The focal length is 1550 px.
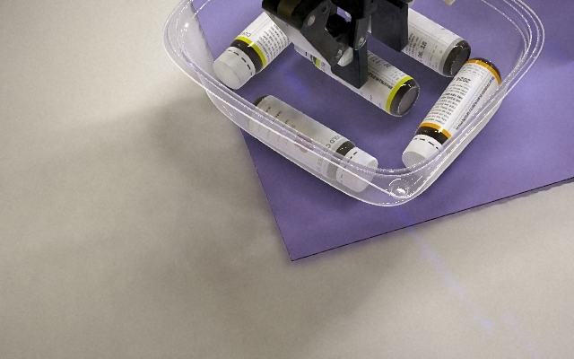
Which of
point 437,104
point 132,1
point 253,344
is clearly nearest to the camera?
point 253,344

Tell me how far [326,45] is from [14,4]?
253 millimetres

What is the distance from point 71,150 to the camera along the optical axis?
2.939 ft

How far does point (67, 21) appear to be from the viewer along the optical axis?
3.129 ft

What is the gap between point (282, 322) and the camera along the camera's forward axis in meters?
0.822

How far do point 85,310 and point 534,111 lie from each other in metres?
0.280

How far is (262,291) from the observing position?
2.737ft

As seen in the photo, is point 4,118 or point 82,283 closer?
point 82,283

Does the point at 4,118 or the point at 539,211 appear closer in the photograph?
the point at 539,211

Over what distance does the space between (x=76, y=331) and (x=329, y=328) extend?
5.30 inches

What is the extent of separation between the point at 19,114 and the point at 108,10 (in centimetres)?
9.2

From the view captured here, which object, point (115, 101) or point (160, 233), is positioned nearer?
point (160, 233)

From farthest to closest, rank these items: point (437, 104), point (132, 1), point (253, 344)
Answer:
point (132, 1), point (437, 104), point (253, 344)

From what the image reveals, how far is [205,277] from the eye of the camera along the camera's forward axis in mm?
841

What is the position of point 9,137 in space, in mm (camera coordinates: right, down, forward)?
(-162, -24, 903)

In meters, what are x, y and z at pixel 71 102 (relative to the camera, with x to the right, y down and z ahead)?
(-0.127, -0.045, 0.916)

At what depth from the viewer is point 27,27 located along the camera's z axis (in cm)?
95.2

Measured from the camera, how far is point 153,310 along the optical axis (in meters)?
0.831

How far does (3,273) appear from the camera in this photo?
33.44 inches

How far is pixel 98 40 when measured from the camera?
943mm

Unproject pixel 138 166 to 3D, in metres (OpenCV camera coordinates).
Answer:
(-0.085, -0.007, 0.887)

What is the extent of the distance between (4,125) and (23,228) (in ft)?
0.247

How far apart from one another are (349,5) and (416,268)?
14.6 cm
